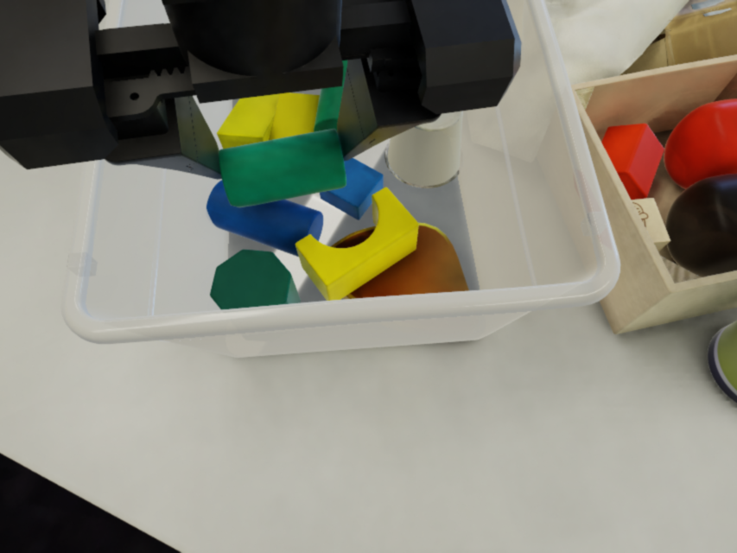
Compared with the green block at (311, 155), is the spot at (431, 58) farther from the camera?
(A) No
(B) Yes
A
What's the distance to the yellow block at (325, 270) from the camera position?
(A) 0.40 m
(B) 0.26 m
B
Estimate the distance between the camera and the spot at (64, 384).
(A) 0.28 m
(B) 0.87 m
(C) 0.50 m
A
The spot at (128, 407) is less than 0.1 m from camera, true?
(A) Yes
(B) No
B
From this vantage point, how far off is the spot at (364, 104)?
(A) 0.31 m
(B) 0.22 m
B
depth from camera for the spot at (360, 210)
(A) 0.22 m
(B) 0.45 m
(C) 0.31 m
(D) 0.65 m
C
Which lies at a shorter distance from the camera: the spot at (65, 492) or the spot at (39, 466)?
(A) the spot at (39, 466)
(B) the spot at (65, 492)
A
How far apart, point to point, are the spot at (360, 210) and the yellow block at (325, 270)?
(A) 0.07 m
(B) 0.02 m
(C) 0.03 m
A
